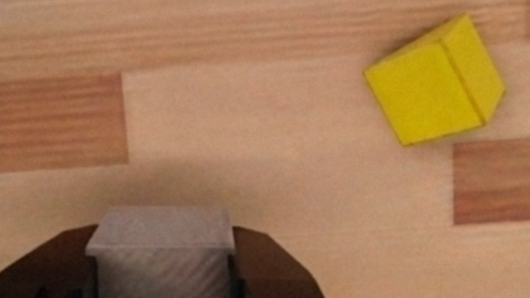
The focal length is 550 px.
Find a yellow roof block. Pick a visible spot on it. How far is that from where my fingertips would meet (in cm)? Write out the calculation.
Where the fingertips would meet: pixel (167, 266), depth ≈ 13.2 cm
Yellow roof block: pixel (460, 74), depth ≈ 15.8 cm
Forward = object depth - fingertip depth = 15.8 - 13.2 = 2.6 cm
Right of the fingertips ≈ 8.3 cm
Down from the fingertips ≈ -4.8 cm
Straight-line distance = sqrt(forward^2 + right^2 + down^2) = sqrt(2.6^2 + 8.3^2 + (-4.8)^2) = 9.9 cm
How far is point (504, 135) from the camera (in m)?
0.181
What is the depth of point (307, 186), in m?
0.184
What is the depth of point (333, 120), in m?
0.181
